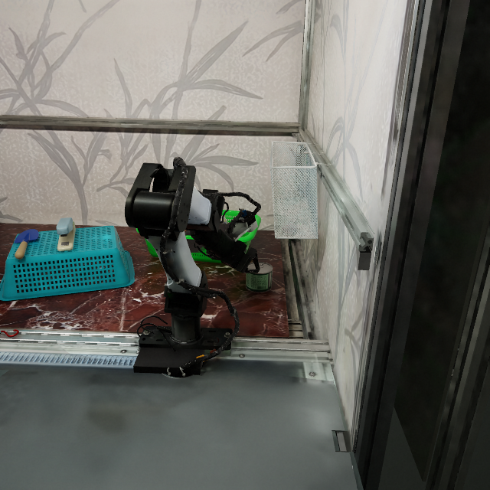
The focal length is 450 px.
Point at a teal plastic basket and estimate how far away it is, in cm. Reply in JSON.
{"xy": [48, 253], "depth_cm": 119.9}
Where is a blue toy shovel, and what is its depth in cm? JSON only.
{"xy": [22, 238], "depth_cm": 127.9}
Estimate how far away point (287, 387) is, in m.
0.884
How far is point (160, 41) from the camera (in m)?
1.501
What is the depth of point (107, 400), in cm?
83.9
